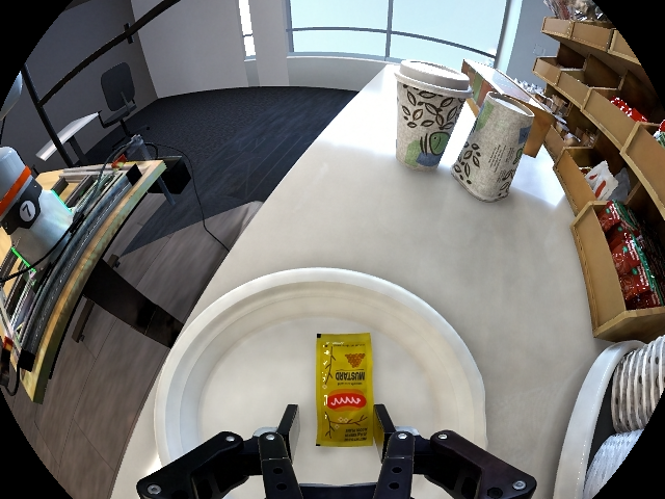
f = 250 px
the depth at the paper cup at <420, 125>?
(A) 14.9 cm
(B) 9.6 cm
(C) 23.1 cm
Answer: C
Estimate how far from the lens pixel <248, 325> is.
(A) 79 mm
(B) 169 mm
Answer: B
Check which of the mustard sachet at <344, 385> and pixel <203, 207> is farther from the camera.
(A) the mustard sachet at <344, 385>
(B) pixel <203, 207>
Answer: B
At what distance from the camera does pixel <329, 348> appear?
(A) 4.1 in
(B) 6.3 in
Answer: B
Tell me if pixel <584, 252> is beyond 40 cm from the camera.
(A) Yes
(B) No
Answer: B
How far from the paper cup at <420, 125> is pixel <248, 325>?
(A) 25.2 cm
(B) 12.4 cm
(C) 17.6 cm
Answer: A
